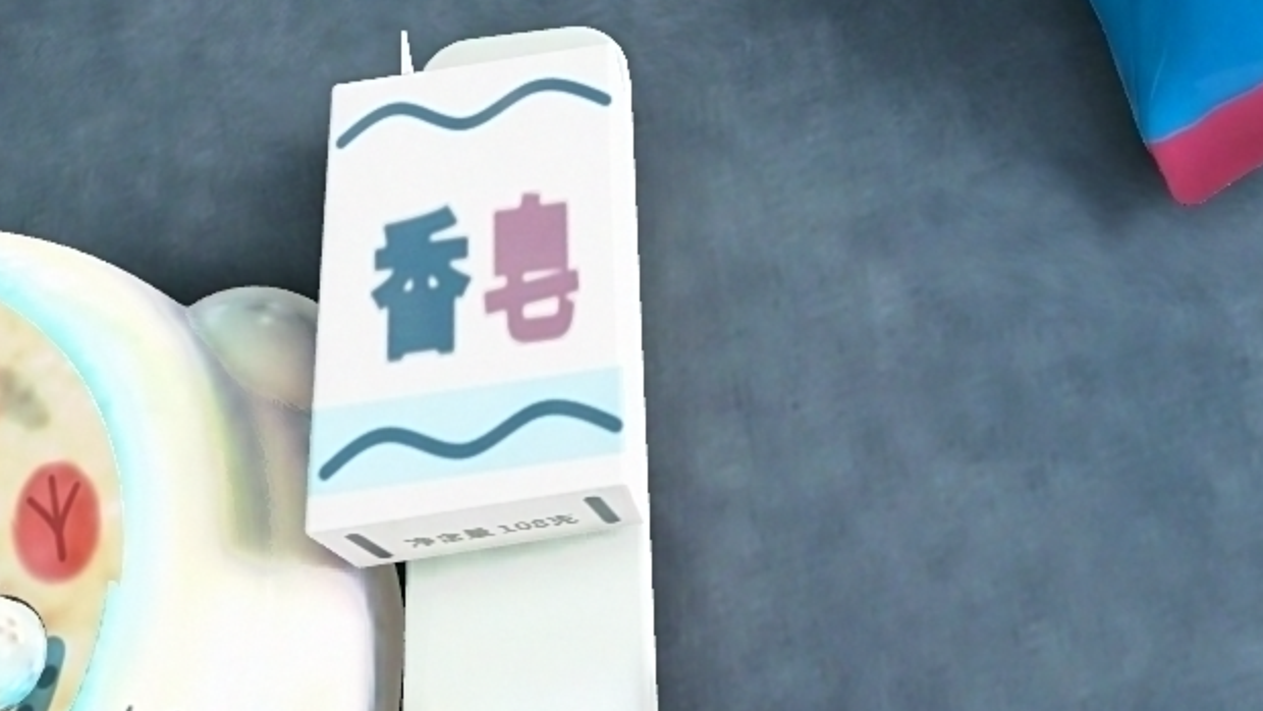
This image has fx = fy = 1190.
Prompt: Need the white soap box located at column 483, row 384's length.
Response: That's around 10.1 cm.

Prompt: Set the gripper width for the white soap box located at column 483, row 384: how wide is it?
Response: About 6.4 cm across.

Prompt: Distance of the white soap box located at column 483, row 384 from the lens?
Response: Roughly 22.8 cm from the viewpoint.

